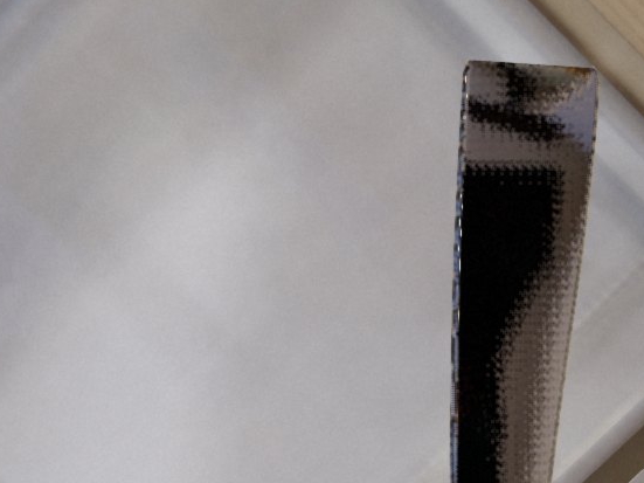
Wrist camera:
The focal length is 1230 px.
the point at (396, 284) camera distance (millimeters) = 379
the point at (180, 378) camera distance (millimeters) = 382
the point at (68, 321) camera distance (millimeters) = 379
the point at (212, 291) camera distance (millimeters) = 378
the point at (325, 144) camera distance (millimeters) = 373
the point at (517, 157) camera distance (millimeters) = 156
